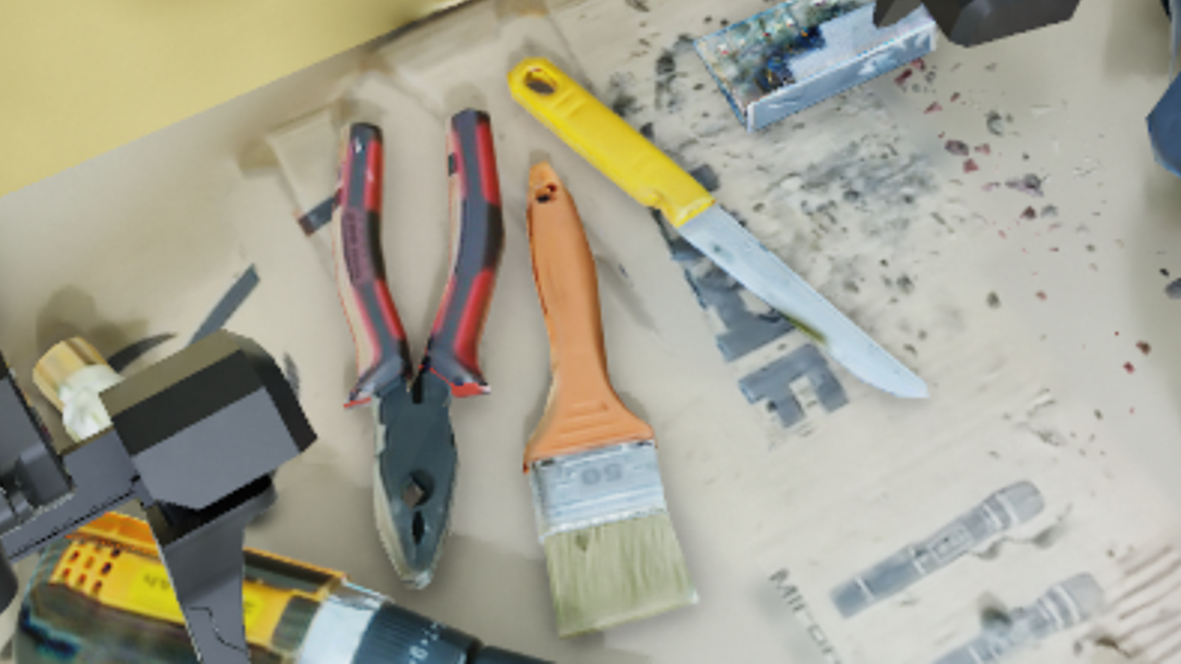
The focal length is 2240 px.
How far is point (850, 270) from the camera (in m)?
0.96
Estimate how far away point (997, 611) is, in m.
0.88
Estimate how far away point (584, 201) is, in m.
0.97
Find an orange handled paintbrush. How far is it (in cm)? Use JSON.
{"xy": [584, 468], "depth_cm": 89.1}
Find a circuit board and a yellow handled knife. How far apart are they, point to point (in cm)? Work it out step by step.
Circuit board: pixel (841, 34), depth: about 99.6 cm
Yellow handled knife: pixel (701, 222), depth: about 96.1 cm
Gap across the image: about 10.2 cm
Depth gap = 99.6 - 96.1 = 3.5 cm
Distance = sqrt(gap across the image^2 + depth gap^2) = sqrt(10.2^2 + 3.5^2) = 10.8 cm
